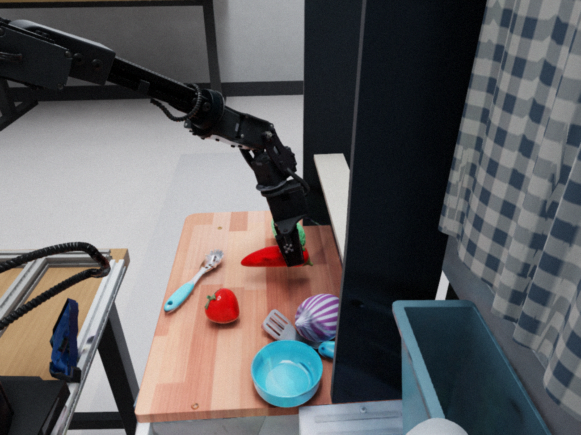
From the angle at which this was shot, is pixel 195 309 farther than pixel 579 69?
Yes

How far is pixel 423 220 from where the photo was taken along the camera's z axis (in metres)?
0.339

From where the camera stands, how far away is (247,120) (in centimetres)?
48.8

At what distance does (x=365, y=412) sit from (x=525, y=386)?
0.715 ft

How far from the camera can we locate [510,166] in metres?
0.235

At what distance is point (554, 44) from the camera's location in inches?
7.85

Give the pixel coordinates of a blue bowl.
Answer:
[287,383]

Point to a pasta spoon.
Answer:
(210,263)

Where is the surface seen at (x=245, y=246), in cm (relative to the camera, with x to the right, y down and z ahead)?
(-6.8, 4.5, 68.5)

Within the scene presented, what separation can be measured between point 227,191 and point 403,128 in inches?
67.50

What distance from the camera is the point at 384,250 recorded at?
35.1 centimetres

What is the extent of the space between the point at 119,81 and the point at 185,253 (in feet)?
1.134

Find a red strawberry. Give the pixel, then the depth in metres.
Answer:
[217,307], 0.518 metres

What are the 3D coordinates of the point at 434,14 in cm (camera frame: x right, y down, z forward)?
(8.6, -12.1, 26.6)

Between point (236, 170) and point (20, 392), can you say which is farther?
point (236, 170)

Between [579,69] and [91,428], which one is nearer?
[579,69]

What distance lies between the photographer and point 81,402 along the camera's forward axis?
3.477 ft

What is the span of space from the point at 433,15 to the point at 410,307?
7.32 inches

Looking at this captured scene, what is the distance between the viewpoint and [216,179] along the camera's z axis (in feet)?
6.806

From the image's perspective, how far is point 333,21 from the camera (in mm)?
553
